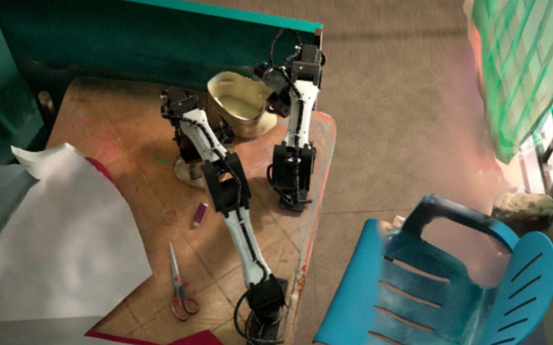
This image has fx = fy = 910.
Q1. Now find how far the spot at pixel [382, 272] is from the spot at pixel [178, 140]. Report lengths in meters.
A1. 0.77

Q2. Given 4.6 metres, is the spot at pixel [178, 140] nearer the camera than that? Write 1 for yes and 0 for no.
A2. 1

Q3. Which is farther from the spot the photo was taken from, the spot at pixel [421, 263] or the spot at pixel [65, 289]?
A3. spot at pixel [421, 263]

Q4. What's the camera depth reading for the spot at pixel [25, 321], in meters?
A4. 2.29

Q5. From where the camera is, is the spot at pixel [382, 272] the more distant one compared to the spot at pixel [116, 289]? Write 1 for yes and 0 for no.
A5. 1

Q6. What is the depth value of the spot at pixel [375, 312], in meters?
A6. 2.64

